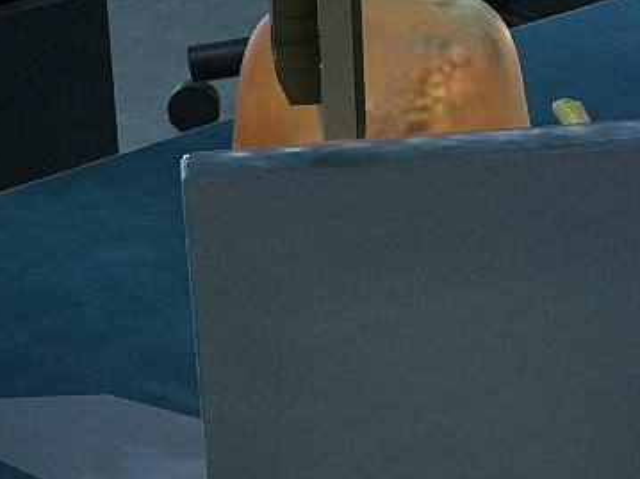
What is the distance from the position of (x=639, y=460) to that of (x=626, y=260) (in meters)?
0.036

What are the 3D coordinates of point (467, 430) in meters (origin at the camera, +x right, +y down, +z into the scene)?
(0.025, 0.032, 0.477)

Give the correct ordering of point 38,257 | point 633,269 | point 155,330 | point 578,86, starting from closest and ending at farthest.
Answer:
point 633,269 < point 155,330 < point 38,257 < point 578,86

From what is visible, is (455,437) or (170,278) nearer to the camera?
(455,437)

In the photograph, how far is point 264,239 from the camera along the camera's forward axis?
462mm

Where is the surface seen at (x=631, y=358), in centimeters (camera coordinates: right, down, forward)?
(5.2, 2.0, 47.5)

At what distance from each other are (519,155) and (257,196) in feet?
0.139

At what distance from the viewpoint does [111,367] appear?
625 mm

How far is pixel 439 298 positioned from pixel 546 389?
2.5 centimetres

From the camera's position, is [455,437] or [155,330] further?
[155,330]

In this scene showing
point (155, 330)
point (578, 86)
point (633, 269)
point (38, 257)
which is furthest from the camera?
point (578, 86)

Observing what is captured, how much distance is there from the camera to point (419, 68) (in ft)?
2.172

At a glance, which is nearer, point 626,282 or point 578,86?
point 626,282

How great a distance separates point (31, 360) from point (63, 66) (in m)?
0.287

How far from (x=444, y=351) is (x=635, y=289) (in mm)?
33

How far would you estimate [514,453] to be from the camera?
0.479 m

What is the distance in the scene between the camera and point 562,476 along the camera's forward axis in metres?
0.481

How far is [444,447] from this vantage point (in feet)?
1.567

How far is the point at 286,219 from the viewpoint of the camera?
46.1 cm

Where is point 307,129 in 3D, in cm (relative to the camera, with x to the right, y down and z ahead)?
(-0.3, -2.6, 66.7)

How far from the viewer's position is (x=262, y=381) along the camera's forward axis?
18.54 inches

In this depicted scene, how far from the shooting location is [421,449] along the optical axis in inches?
18.80
